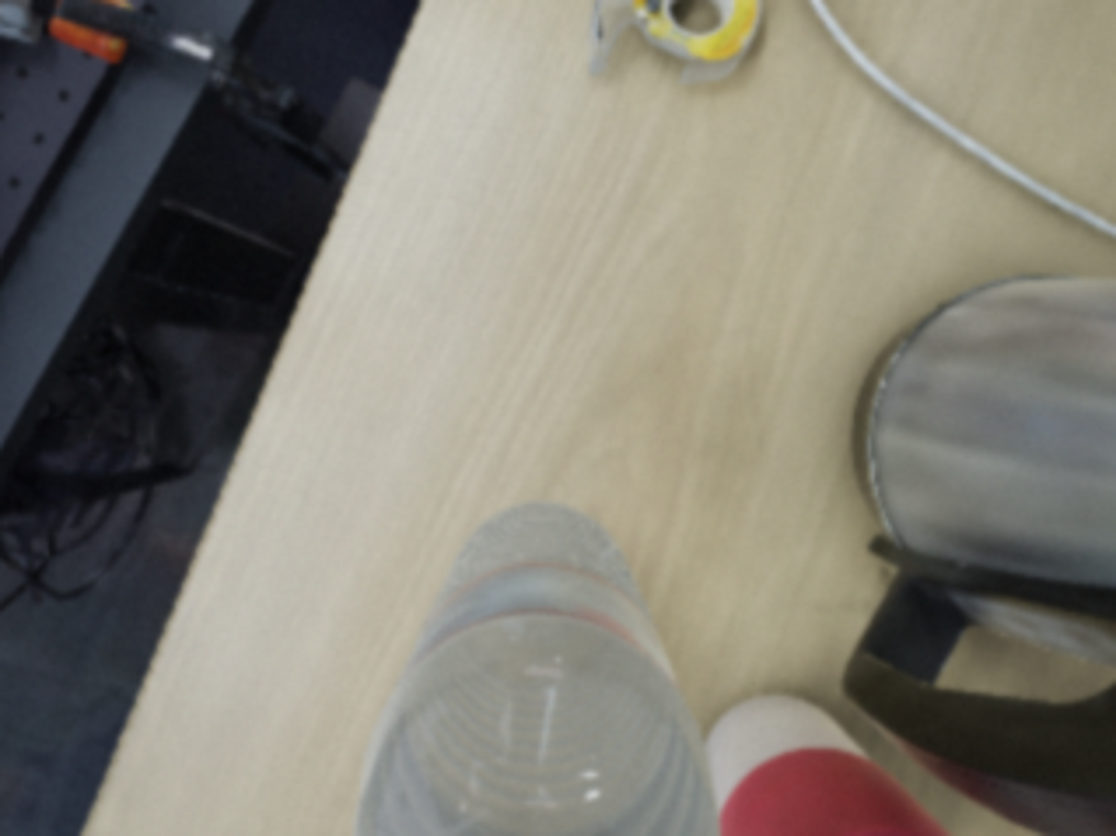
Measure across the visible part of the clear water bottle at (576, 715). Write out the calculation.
True span ≈ 5.5 cm
Edge pixels: (381, 710), (695, 719)
Span in the image = √((695 − 381)² + (719 − 710)²) = 314 px
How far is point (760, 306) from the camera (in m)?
0.348
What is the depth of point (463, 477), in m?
0.349
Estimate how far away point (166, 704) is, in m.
0.349
